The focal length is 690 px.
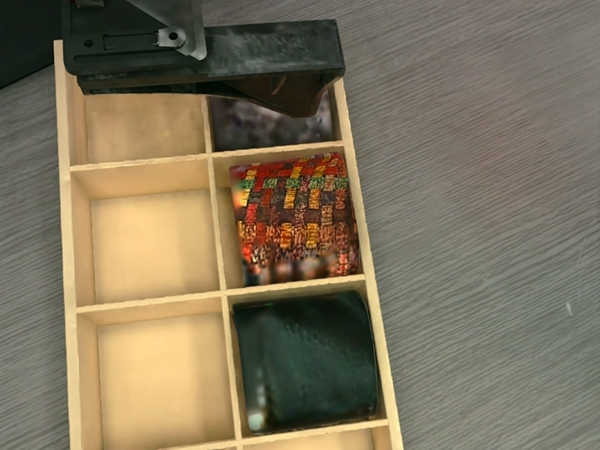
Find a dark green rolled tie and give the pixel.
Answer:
(315,375)

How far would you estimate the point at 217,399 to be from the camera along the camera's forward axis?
391 millimetres

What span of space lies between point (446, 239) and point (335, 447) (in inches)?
5.69

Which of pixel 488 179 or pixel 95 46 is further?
pixel 488 179

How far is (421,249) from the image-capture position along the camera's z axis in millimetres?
432

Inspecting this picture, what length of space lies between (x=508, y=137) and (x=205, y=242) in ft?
0.692

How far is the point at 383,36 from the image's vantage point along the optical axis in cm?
47.2

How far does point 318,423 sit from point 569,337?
17.2 centimetres

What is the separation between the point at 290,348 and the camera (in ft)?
1.133

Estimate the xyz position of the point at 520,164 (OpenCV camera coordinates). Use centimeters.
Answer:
(14.5, -3.9, 45.3)

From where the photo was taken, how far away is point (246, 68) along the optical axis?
257mm

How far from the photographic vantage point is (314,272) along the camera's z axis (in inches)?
14.43

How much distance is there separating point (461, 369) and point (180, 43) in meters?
0.264

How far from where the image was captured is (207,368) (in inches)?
15.59

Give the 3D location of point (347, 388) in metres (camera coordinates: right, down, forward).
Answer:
(0.024, 0.082, 0.348)

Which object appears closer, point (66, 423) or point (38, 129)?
point (66, 423)

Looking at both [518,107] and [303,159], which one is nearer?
[303,159]

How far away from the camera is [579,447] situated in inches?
15.93
